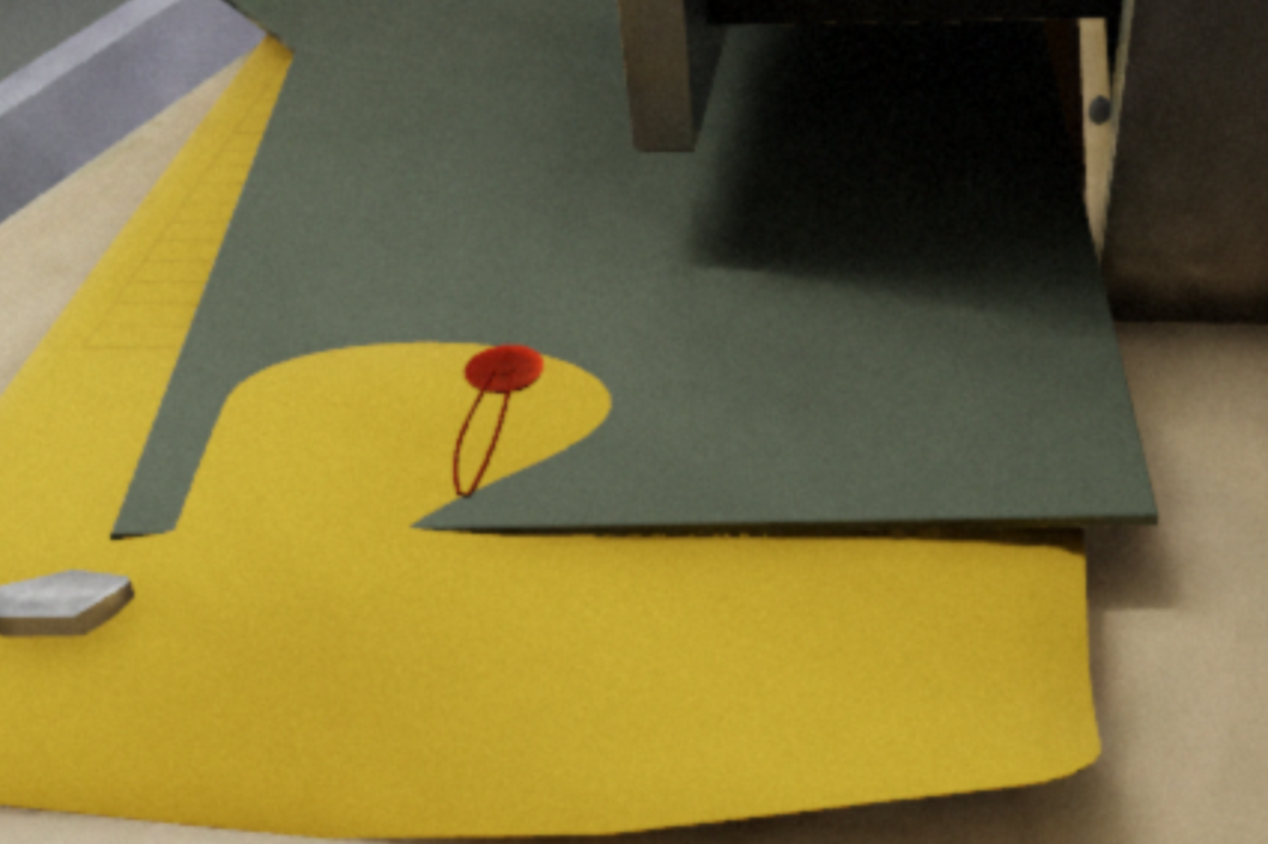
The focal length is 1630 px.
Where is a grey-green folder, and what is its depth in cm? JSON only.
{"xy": [446, 108], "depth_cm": 44.1}
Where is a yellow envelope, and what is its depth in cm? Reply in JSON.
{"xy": [526, 693], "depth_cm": 28.8}
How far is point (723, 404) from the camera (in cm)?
33.2
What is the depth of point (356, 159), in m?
0.424
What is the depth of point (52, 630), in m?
0.304
